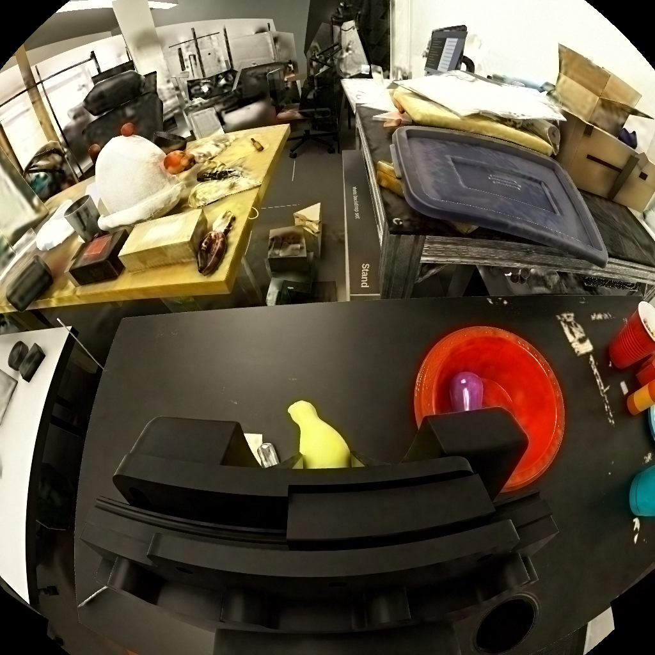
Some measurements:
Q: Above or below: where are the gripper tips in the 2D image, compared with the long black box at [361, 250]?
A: In the 2D image, the gripper tips are below the long black box at [361, 250].
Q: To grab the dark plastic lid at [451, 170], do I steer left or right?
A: The dark plastic lid at [451, 170] is positioned to the gripper's right.
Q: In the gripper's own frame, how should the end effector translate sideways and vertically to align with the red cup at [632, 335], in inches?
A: The sideways and vertical offset from the gripper's axis to the red cup at [632, 335] is 17.3 inches to the right and 0.7 inches up.
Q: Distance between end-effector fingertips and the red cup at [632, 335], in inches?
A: Straight-line range from the fingertips to the red cup at [632, 335]: 17.7 inches.
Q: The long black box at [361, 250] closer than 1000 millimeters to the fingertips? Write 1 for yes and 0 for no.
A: 1
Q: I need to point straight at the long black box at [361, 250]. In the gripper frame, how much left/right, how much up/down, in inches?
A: To line the gripper up with the long black box at [361, 250] in its own frame, it should move 3.1 inches to the right and 1.6 inches up.
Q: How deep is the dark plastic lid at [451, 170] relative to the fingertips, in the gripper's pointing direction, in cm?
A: Only counting the approach direction, the dark plastic lid at [451, 170] is forward of the fingertip plane by 30.6 centimeters.
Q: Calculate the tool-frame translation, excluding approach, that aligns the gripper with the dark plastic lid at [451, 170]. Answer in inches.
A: The in-plane displacement from the gripper axis to the dark plastic lid at [451, 170] amounts to 7.6 inches to the right and 7.6 inches up.
